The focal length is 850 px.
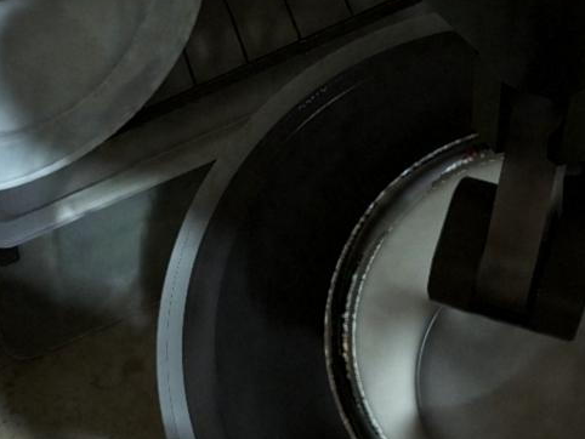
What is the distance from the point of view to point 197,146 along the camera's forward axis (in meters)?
0.566

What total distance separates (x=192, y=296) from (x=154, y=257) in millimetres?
269

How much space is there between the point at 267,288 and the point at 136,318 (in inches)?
9.14

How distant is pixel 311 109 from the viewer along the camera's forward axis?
35.8 centimetres

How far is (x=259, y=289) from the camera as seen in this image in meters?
0.381

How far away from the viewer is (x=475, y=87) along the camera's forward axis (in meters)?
0.131

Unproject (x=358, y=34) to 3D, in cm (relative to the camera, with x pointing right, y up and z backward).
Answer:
(4.5, 12.5, -57.5)

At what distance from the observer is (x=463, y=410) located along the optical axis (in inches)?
10.68

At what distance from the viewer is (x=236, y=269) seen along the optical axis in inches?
14.17

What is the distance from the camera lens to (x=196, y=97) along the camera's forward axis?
54.4 cm

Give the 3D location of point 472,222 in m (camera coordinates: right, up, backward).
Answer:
(0.031, -0.001, -0.142)

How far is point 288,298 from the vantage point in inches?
16.15

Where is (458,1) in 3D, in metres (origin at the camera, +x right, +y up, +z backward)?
(0.023, 0.030, -0.116)

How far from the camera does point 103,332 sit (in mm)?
602
